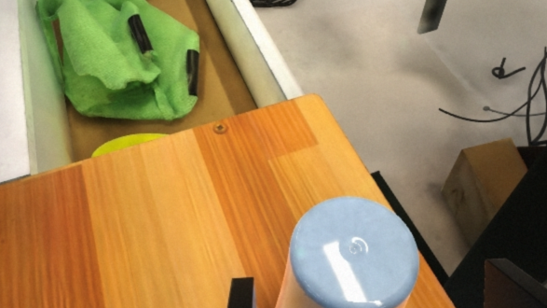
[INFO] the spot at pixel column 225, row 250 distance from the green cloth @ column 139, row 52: 24.1 cm.
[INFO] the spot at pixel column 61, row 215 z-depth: 22.2 cm.
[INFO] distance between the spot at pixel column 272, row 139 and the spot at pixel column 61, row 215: 11.1 cm.
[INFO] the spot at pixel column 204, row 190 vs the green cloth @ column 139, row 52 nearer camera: The spot at pixel column 204, row 190.
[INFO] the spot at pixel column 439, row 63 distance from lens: 112.3 cm.
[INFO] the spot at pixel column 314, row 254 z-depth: 13.6 cm.
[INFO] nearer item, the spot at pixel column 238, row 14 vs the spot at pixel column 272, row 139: The spot at pixel column 272, row 139.
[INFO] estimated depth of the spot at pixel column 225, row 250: 21.0 cm.
